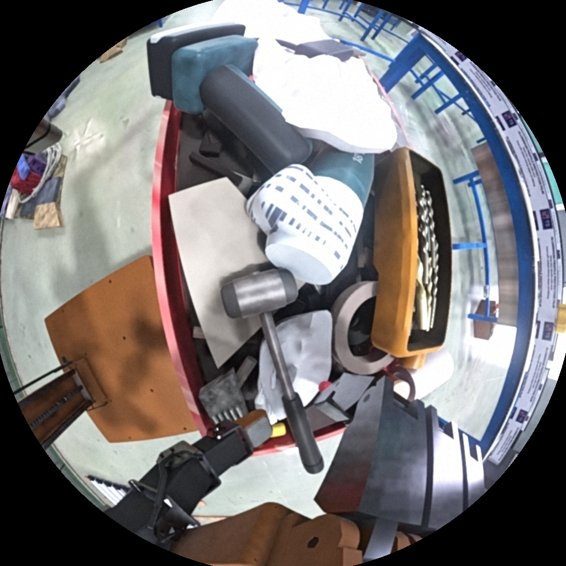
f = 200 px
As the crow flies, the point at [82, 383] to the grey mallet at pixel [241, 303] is 30.0 inches.
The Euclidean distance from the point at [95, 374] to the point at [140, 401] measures 7.8 inches.
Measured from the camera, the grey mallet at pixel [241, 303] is 5.6 inches away.
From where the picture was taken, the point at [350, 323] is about 10.2 inches away.
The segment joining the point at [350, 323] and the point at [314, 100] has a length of 10.5 inches.
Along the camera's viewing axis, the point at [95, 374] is 16.9 inches out.
